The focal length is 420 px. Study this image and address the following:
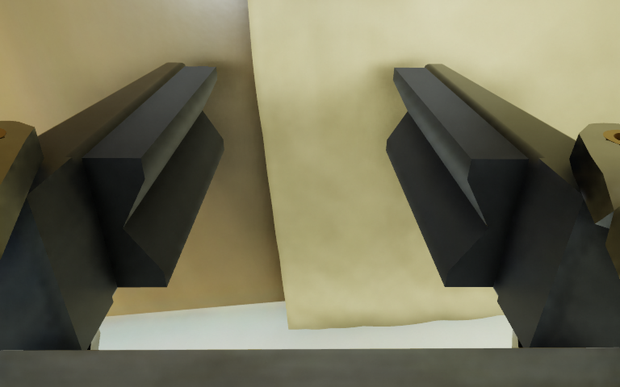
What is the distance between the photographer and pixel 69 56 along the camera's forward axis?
12.9cm

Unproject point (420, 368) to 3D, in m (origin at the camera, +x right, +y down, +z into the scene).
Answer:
(0.007, 0.011, 0.026)

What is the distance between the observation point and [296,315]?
0.592ft

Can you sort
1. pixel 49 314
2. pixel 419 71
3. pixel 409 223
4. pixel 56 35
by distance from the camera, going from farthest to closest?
pixel 409 223, pixel 56 35, pixel 419 71, pixel 49 314

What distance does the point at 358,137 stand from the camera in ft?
0.462

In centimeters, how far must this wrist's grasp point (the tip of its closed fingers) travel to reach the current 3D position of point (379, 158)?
4.5

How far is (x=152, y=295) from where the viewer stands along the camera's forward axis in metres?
0.178

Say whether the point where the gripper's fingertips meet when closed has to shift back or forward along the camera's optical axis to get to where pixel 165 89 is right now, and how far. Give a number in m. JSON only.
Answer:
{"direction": "back", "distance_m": 0.025}

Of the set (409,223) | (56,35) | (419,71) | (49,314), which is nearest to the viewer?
(49,314)

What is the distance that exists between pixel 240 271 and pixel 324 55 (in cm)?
9.2

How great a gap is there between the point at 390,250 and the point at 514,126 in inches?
4.13

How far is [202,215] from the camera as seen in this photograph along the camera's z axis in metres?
0.159

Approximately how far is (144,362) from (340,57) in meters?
0.116

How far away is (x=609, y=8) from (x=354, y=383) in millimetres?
143

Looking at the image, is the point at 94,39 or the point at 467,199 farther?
the point at 94,39

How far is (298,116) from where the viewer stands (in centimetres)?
13.7

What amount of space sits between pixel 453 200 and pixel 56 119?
13.0 cm

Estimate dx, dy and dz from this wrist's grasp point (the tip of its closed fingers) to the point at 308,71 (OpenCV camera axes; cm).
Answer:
(0.1, -1.6, 2.2)

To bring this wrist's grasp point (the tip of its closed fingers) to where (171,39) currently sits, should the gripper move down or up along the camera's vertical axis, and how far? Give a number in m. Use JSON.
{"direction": "up", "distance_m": 0.025}

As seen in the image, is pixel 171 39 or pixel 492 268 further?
pixel 171 39

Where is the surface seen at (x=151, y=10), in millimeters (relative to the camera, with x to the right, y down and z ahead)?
(-46, -53, 123)

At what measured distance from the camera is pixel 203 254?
168 mm

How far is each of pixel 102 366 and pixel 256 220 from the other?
135 mm

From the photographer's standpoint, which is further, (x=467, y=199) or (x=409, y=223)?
(x=409, y=223)

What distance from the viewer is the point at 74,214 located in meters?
0.052

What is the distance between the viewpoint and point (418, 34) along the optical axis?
125mm

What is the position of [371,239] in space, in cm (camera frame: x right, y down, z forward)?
(2.3, 1.8, 16.1)
